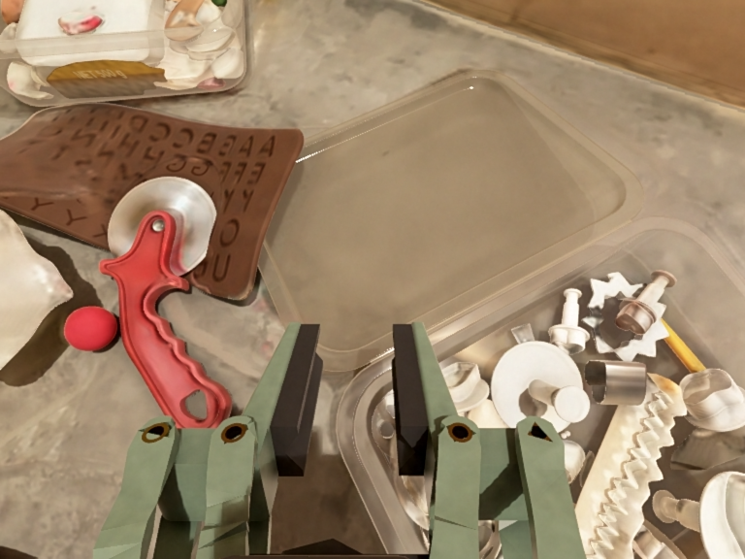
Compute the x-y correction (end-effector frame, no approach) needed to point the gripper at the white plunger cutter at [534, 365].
right: 100 mm, then down: 50 mm

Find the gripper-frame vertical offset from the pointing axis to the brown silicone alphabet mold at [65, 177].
up: 42 mm

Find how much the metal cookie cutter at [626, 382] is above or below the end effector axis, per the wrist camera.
down: 50 mm

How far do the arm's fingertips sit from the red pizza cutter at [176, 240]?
156 mm

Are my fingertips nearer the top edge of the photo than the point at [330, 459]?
yes

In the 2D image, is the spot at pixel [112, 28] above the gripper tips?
yes

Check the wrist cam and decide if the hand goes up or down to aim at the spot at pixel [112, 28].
up

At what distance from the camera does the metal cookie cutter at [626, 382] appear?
201 mm

